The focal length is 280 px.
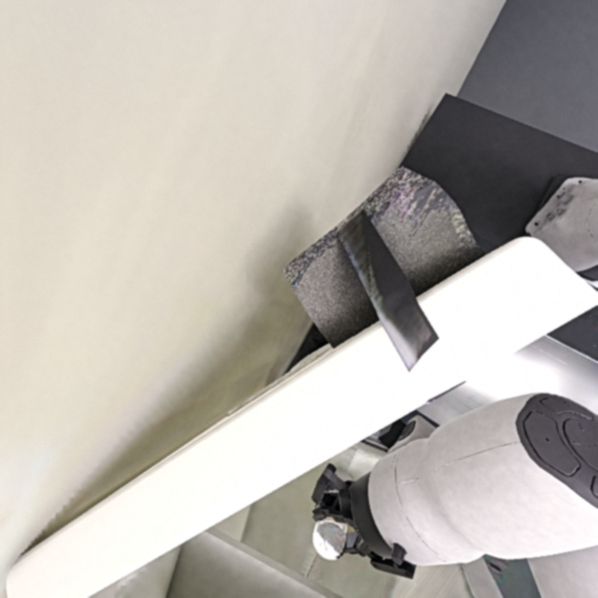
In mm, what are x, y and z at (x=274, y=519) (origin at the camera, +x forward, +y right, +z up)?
(524, -46, -407)

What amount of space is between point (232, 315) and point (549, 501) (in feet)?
0.847

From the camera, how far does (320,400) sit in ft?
0.451

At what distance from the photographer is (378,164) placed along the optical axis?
0.572m

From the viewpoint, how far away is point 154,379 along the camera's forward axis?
0.709 ft

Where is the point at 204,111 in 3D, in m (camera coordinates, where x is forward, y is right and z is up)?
(0.143, -0.048, 0.095)

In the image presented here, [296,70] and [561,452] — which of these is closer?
[561,452]

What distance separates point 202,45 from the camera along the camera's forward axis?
4.97 inches

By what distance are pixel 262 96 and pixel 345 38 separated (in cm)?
11.9

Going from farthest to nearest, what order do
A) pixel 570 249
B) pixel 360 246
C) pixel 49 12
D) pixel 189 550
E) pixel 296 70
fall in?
1. pixel 570 249
2. pixel 189 550
3. pixel 296 70
4. pixel 360 246
5. pixel 49 12

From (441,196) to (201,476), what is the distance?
193 mm

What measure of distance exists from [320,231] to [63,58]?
355 mm

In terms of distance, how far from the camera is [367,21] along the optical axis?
25.1 cm

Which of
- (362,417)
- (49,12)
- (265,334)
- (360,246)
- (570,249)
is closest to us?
(49,12)

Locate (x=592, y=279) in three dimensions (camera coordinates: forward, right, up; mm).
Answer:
(647, 669, 44)

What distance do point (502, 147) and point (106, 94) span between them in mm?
911

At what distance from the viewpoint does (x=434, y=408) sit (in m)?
0.570

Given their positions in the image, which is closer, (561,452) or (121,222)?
(121,222)

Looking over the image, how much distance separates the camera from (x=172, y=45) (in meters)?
0.115

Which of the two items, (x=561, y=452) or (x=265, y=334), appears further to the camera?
(x=265, y=334)

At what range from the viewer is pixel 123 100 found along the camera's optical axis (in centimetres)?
10.9

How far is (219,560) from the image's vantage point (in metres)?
0.258

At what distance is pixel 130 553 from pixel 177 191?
0.631 feet
